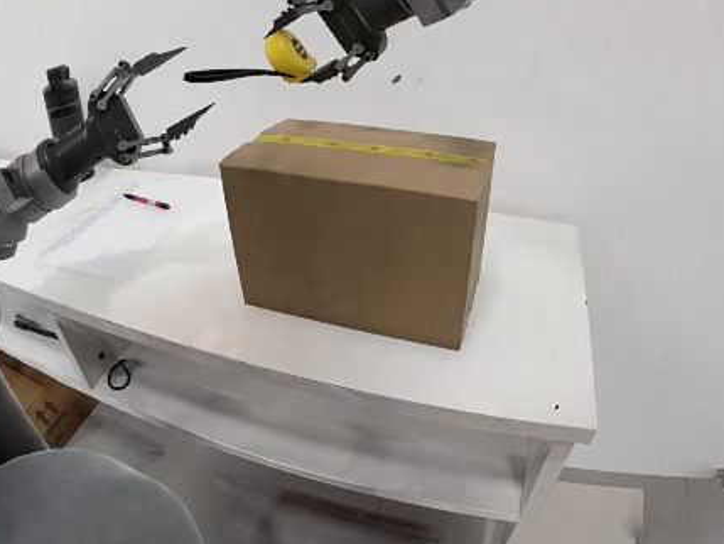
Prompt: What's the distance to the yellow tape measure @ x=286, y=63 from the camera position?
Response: 0.465 metres

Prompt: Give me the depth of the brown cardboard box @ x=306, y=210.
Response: 0.460 metres

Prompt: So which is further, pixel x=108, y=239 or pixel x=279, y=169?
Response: pixel x=108, y=239

